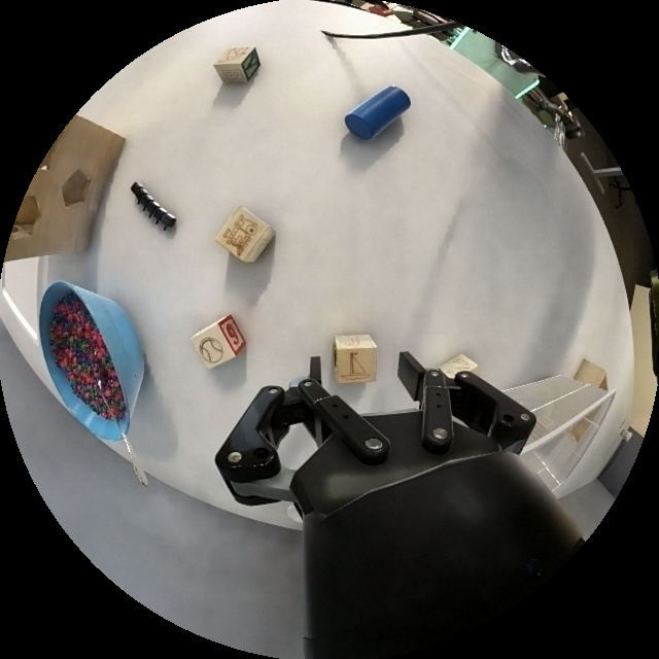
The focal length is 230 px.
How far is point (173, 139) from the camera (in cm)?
13.0
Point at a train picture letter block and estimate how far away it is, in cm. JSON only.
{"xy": [239, 241], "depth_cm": 14.1}
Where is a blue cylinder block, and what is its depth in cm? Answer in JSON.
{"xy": [367, 116], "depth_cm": 11.7}
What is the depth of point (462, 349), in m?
0.207
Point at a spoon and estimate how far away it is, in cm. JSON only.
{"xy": [143, 483], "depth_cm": 8.8}
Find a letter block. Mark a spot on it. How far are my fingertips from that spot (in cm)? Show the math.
Where the fingertips would meet: at (359, 364), depth ≈ 17.3 cm
Letter block: at (353, 353), depth ≈ 16.8 cm
Forward = object depth − fingertip depth = 16.8 − 17.3 = -0.5 cm
Right of the fingertips ≈ -0.5 cm
Down from the fingertips ≈ -0.8 cm
Total distance = √(forward² + right² + down²) = √((-0.5)² + (-0.5)² + (-0.8)²) = 1.1 cm
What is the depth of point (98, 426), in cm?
15.2
